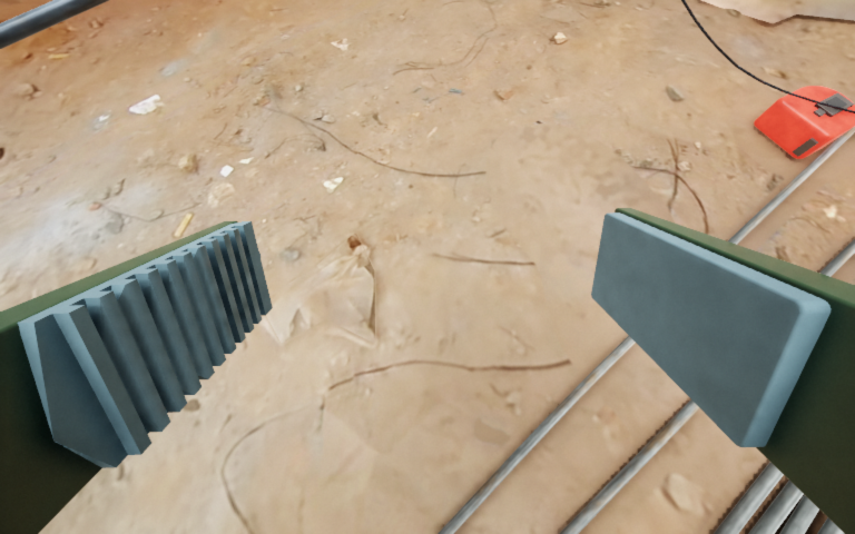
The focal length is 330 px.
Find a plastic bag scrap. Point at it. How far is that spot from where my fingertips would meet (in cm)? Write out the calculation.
Where the fingertips would meet: pixel (426, 262), depth ≈ 8.4 cm
Plastic bag scrap: pixel (340, 292), depth ≈ 33.0 cm
Forward = object depth - fingertip depth = 33.0 - 8.4 = 24.6 cm
Right of the fingertips ≈ -8.7 cm
Down from the fingertips ≈ 2.6 cm
Total distance = √(forward² + right² + down²) = √(24.6² + (-8.7)² + 2.6²) = 26.2 cm
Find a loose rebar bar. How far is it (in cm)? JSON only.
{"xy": [562, 411], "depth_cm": 27.5}
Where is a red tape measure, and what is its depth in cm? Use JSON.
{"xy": [793, 125], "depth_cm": 35.9}
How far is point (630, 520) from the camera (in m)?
0.253
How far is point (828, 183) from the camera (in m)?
0.360
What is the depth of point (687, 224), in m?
0.346
